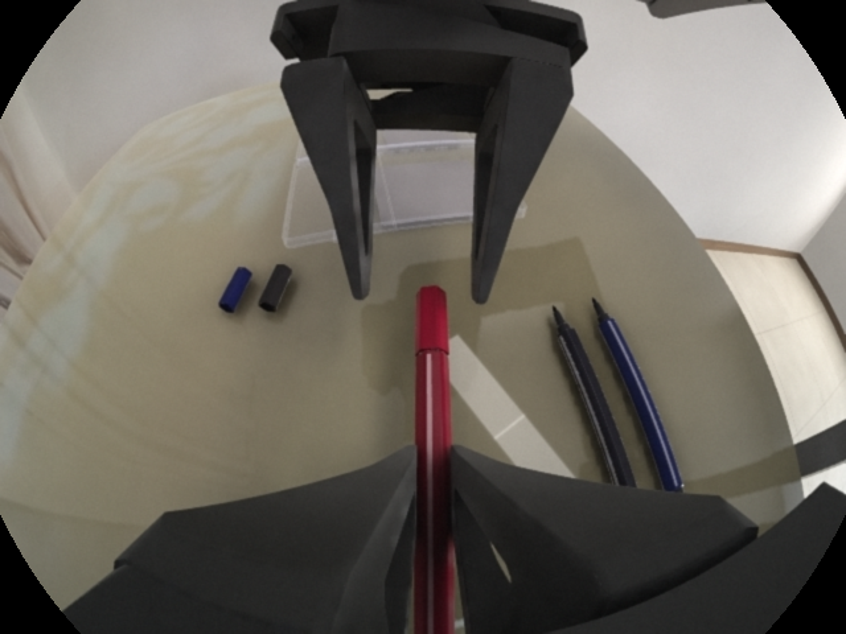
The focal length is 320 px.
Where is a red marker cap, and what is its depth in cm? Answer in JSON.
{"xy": [428, 336], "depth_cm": 10.5}
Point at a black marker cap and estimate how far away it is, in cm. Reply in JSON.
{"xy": [272, 289], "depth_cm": 15.6}
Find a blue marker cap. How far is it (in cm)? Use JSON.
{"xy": [239, 287], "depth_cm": 16.0}
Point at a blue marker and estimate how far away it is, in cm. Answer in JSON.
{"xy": [617, 353], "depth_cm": 14.3}
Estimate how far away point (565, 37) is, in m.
0.071
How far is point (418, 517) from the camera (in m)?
0.075
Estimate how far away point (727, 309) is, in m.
0.172
